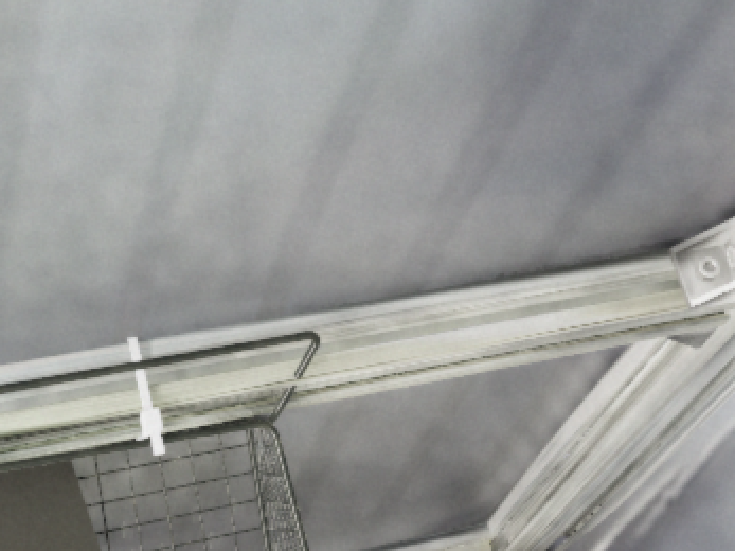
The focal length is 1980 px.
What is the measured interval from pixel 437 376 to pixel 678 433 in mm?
219

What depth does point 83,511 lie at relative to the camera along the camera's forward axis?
837 millimetres

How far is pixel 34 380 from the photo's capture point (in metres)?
0.75

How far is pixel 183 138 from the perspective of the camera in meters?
0.63

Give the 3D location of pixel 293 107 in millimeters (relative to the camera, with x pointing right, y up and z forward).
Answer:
(-23, 53, 627)

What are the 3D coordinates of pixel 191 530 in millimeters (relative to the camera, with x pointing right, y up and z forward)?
(-91, -133, 1051)

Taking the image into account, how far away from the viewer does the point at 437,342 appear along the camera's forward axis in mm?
802

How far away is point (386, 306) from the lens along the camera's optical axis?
805 mm

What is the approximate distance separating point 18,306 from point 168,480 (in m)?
0.26

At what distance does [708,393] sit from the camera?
96.1 cm

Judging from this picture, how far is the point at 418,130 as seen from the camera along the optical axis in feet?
2.19

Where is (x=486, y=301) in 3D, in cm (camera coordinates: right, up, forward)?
(4.9, -1.1, 81.5)

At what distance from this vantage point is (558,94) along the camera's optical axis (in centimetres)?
67.1

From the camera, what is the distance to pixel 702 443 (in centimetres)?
100.2
